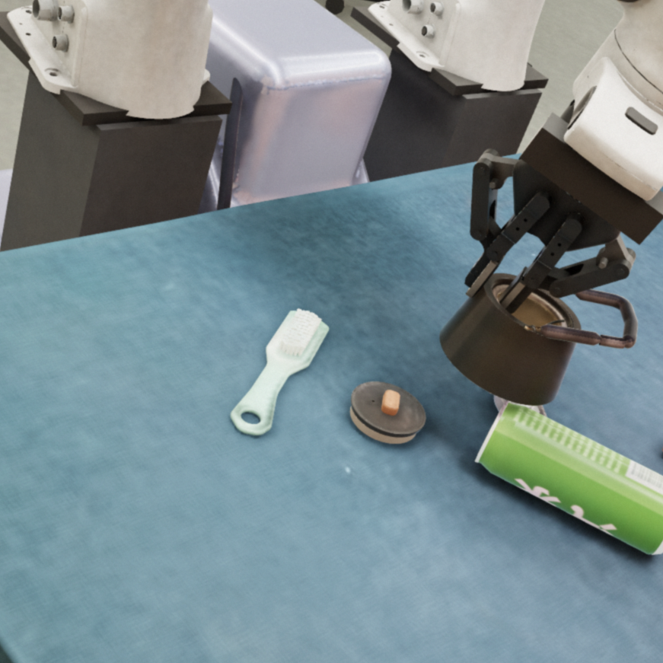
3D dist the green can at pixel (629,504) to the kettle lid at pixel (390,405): 18.3 centimeters
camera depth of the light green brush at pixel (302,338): 94.7 centimeters
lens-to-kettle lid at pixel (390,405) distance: 89.9 centimeters
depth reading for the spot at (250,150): 135.2 centimeters
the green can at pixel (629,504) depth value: 85.4 centimeters
